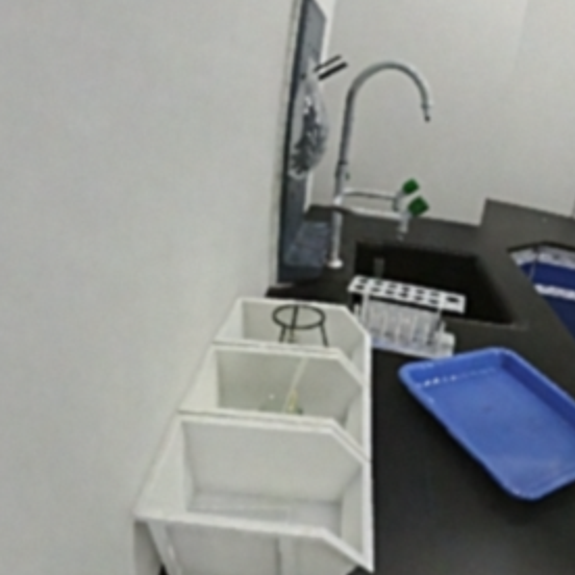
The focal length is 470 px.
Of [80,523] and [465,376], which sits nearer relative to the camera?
[80,523]

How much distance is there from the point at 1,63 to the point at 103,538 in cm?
34.8

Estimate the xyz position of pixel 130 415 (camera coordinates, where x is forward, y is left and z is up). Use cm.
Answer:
(41.6, 15.0, -11.0)

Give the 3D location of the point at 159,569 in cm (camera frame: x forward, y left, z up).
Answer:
(45.8, 16.2, -30.3)

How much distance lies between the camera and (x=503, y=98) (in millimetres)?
1684

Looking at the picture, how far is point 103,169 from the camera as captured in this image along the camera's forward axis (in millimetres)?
341

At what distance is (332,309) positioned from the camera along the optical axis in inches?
31.81

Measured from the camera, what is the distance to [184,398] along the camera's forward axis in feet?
1.869

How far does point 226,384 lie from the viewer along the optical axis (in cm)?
70.0

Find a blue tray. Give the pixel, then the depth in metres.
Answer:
[486,390], 0.782 metres

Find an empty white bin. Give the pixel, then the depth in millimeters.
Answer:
[246,492], 564 millimeters

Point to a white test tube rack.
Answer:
(376, 313)

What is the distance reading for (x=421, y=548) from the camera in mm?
480

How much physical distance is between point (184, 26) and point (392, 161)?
1544 mm

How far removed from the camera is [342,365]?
2.167 ft

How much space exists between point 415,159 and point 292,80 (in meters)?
0.981

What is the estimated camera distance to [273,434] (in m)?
0.522

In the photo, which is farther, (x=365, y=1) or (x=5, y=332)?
(x=365, y=1)

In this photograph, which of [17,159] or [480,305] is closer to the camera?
[17,159]

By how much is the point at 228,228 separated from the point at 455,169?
1.392 m
